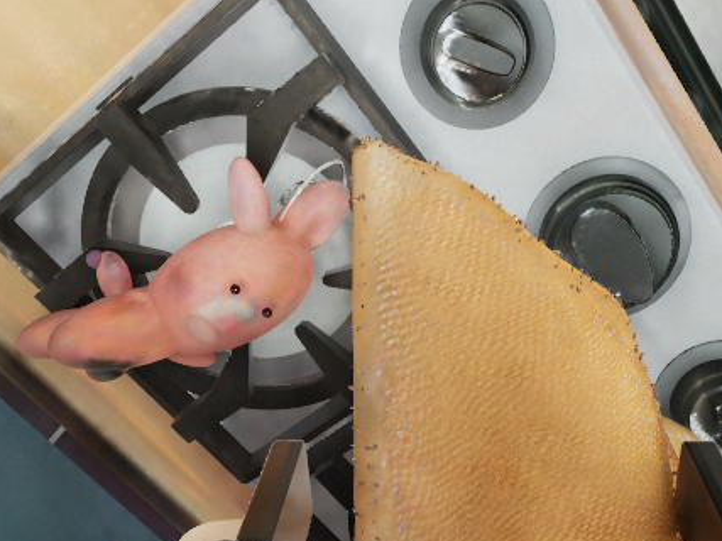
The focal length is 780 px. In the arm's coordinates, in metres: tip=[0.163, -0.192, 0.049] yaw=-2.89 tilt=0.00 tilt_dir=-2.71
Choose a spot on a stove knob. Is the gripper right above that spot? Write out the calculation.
Stove knob: at (494, 27)
Where the gripper would land: (489, 436)
Error right in the image ≈ 0.004 m
Error up in the image ≈ 0.090 m
Image right, in the arm's axes = (cos(yaw), sin(yaw)) = (cos(-2.89), sin(-2.89)) = (-0.969, -0.249)
Image up, in the arm's axes = (-sin(yaw), cos(yaw)) = (0.249, -0.969)
Move = error right × image right + error up × image up = 0.004 × (-0.969, -0.249) + 0.090 × (0.249, -0.969) = (0.019, -0.088) m
Target = tip + move = (0.163, -0.192) + (0.019, -0.088) = (0.182, -0.280) m
Distance to move = √(0.019² + (-0.088)²) = 0.090 m
Lined up (within 0.02 m)? 0.090 ≥ 0.02, so no
